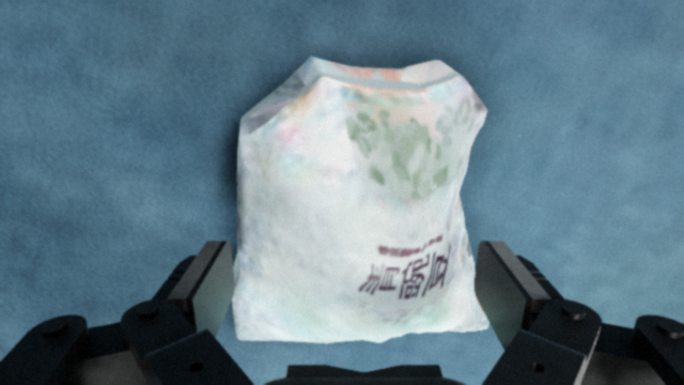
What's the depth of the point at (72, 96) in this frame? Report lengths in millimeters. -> Around 166 millimetres
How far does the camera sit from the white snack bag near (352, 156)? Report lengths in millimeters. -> Around 130 millimetres
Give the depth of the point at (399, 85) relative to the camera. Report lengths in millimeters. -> Around 140 millimetres
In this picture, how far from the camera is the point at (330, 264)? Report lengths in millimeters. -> Around 132 millimetres
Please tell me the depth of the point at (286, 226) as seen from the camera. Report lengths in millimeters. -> Around 140 millimetres
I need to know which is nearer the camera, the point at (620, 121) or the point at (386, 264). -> The point at (386, 264)
